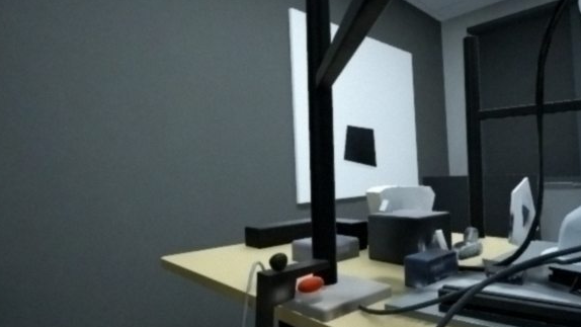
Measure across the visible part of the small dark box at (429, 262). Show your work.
Physical size ~ 4.9 cm
Edge pixels: (426, 251), (435, 282)
Size in pixels = sqrt((435 - 426)**2 + (282 - 251)**2) = 32 px
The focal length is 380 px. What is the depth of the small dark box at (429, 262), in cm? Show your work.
Distance = focal length * physical size / size in pixels = 380 * 4.9 / 32 = 58.2 cm
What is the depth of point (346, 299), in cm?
45.3
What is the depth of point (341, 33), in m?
0.343
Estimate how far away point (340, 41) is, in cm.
34.8
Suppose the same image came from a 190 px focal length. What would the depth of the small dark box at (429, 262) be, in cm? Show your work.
Distance = focal length * physical size / size in pixels = 190 * 4.9 / 32 = 29.1 cm
